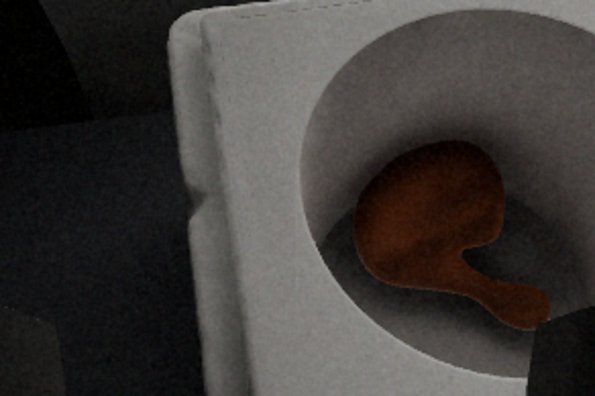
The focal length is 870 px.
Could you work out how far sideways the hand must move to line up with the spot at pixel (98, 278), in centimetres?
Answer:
Should be 7.5 cm to the left.
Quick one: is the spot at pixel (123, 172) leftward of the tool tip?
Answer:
yes
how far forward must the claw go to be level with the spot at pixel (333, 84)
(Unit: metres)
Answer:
0.123 m from the fingertips.
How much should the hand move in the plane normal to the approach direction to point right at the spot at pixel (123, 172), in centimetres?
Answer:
Move 7.0 cm to the left and 9.1 cm down.
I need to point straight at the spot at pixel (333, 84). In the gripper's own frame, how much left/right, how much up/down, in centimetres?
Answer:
In the end effector's frame, pointing the fingers straight at the spot at pixel (333, 84) calls for a shift of 1.0 cm to the right and 1.2 cm down.
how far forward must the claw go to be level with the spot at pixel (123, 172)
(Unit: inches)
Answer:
Close to 9.0 in.
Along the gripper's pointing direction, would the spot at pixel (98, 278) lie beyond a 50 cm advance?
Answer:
no
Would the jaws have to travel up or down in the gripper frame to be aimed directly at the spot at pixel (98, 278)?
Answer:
Move down.
